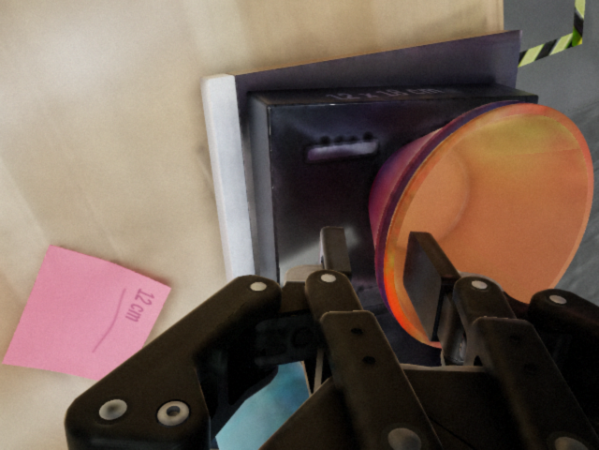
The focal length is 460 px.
[INFO] the pink sticky note at (64, 321) camera range: 0.259 m
[INFO] the point at (443, 223) camera range: 0.272 m
[INFO] the point at (100, 275) camera range: 0.258 m
[INFO] the point at (212, 308) camera range: 0.106 m
[INFO] the point at (59, 26) camera range: 0.211 m
[INFO] the point at (460, 216) camera range: 0.273 m
[INFO] closer to camera (the point at (503, 389) vs the point at (271, 191)): the point at (503, 389)
